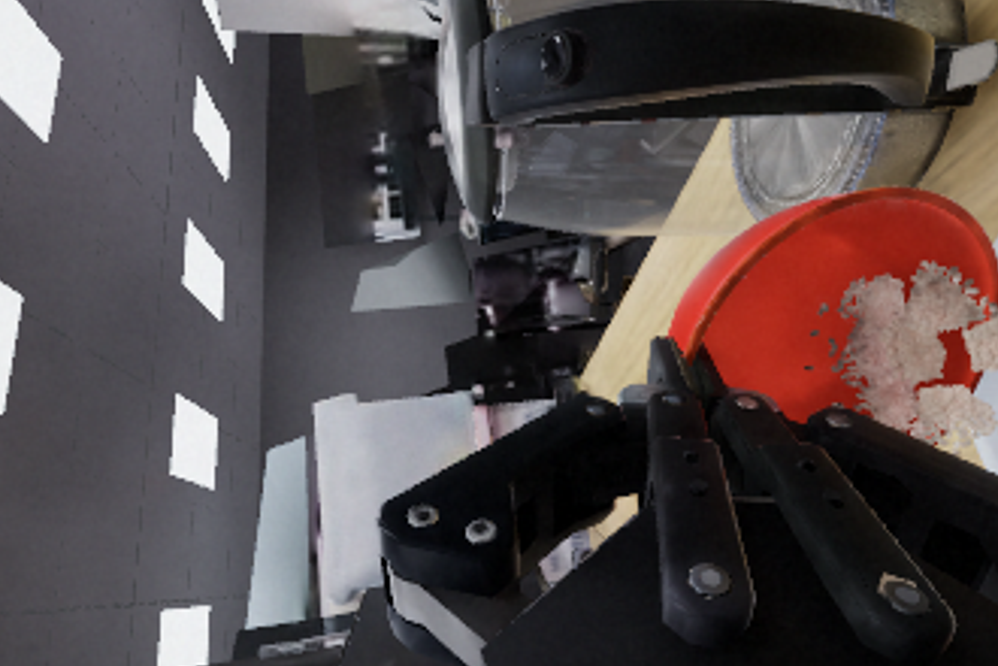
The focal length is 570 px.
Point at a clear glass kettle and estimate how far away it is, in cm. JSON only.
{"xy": [866, 31], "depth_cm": 19.9}
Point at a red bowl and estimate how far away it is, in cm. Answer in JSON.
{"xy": [860, 237], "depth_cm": 18.8}
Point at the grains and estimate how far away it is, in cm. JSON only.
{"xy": [920, 361], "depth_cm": 18.6}
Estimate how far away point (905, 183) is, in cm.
30.5
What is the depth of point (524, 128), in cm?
26.5
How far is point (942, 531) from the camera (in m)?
0.116
